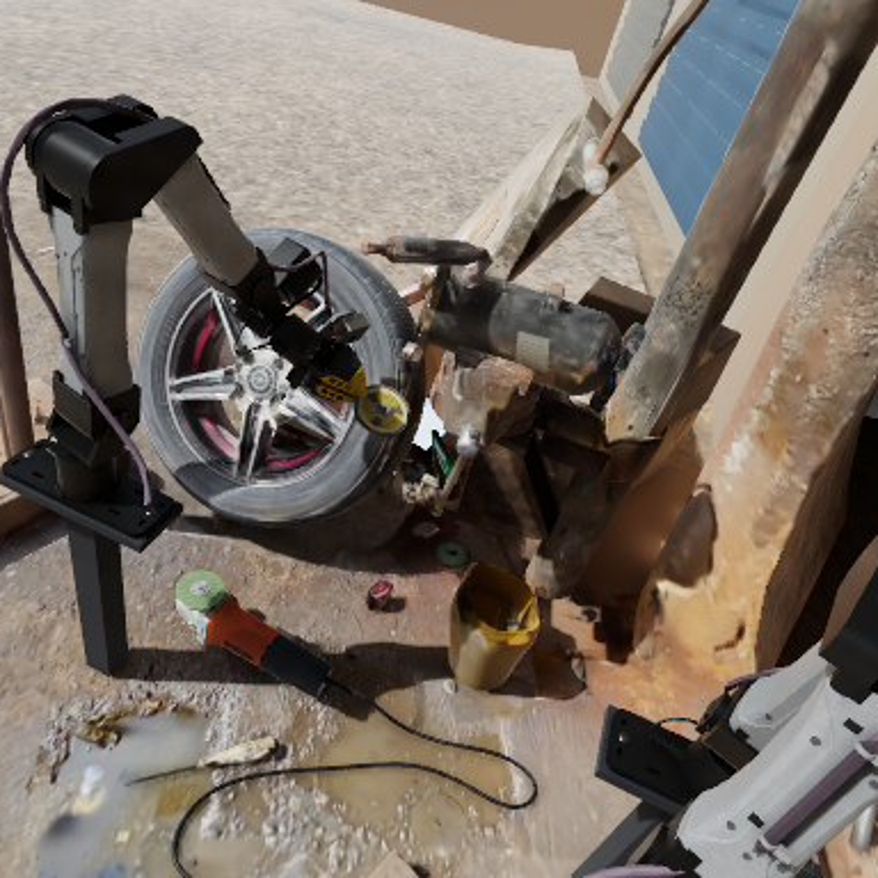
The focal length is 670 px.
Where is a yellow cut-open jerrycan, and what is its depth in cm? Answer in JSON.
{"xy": [492, 595], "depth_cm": 115.5}
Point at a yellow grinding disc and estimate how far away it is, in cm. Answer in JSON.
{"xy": [376, 394], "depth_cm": 93.7}
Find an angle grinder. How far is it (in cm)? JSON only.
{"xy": [243, 634], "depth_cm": 104.9}
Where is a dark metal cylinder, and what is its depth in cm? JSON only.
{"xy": [568, 332], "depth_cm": 81.1}
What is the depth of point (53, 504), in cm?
78.1
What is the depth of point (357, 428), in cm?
111.2
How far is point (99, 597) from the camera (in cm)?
89.5
